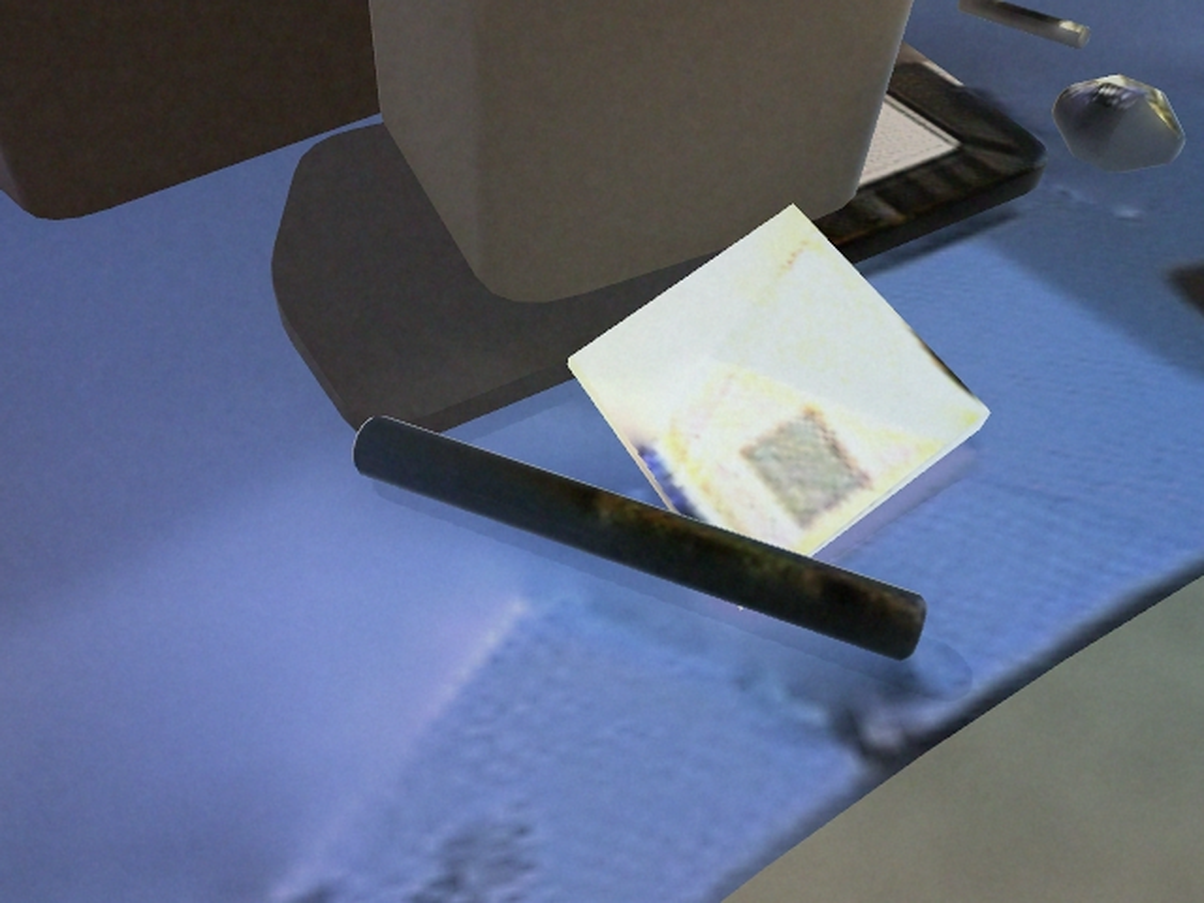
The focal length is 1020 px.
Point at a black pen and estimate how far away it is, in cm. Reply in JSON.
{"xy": [646, 540], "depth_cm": 22.0}
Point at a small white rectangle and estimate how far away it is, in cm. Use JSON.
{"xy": [762, 332], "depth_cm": 26.8}
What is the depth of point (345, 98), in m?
0.338
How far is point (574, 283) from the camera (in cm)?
27.6
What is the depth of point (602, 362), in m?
0.260
